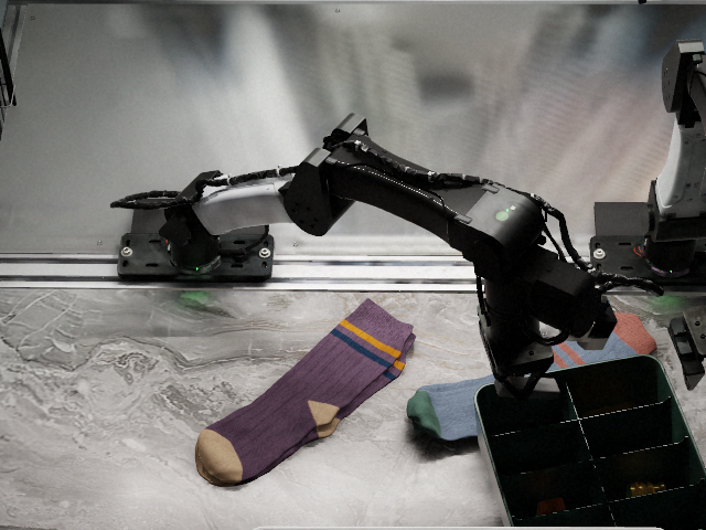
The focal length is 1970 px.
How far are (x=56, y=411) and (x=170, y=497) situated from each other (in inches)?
7.67

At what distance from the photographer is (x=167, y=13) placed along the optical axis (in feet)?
9.397

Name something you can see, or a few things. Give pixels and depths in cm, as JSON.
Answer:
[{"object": "blue sock", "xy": [451, 388], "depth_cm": 242.1}, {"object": "purple sock", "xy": [249, 431], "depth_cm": 238.2}]

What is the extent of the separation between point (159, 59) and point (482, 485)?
84.3 centimetres

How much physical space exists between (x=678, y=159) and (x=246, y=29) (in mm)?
791

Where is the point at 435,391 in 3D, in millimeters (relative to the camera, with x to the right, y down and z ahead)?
(101, 155, 2414)

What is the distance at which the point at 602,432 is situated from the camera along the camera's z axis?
7.652ft

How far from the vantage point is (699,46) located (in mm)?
2122

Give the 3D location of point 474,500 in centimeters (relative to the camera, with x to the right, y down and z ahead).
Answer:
(14.3, 27.7, 232.1)

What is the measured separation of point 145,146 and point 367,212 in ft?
1.081

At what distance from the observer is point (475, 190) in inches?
82.92

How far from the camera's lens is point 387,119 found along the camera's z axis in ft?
8.912

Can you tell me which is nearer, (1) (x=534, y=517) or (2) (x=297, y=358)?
(1) (x=534, y=517)

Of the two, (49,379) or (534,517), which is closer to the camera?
(534,517)

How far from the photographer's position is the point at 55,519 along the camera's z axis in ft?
7.606

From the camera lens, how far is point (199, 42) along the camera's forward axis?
2824mm

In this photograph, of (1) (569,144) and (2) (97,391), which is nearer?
(2) (97,391)

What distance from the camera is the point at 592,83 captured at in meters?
2.752
